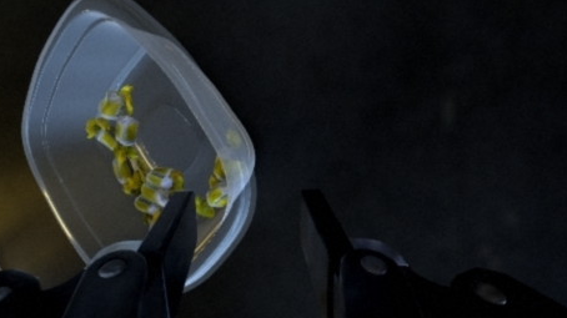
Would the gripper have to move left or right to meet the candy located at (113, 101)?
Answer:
left
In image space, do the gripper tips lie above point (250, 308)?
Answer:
yes
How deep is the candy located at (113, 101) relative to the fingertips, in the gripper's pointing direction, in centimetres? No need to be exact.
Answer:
12
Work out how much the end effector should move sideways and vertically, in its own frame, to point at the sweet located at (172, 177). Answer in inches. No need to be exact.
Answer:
left 2, down 1
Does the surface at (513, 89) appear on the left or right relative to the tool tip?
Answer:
right
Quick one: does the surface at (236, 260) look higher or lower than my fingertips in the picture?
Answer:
lower
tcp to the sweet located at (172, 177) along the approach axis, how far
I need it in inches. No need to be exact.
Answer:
4
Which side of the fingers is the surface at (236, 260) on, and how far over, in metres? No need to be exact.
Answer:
left 0.01
